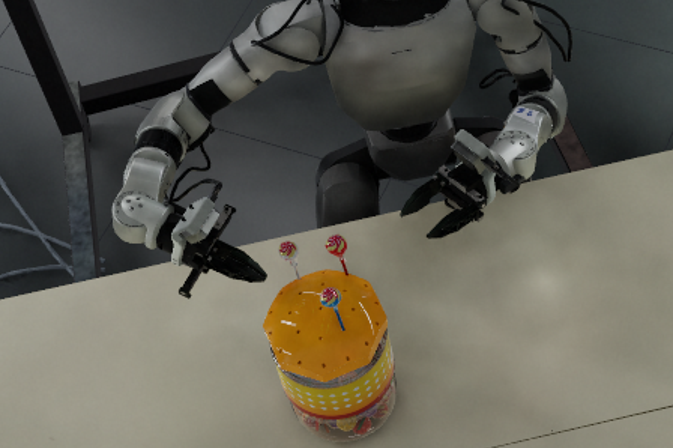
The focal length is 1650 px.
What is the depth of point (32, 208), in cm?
344.9
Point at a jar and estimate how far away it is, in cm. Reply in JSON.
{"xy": [328, 411], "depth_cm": 205.9}
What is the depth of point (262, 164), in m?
3.456
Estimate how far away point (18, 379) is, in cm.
225.1
